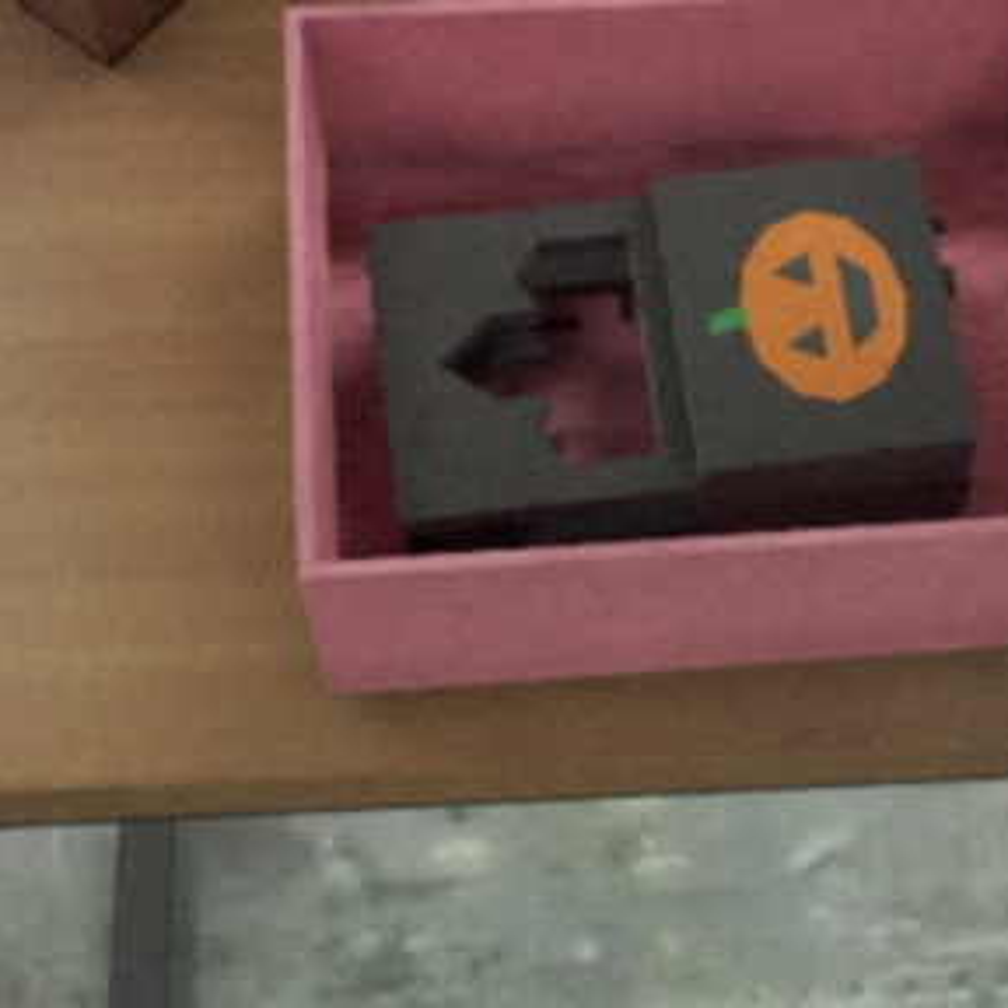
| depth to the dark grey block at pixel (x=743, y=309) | 48.9 centimetres |
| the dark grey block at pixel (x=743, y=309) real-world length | 10.8 centimetres |
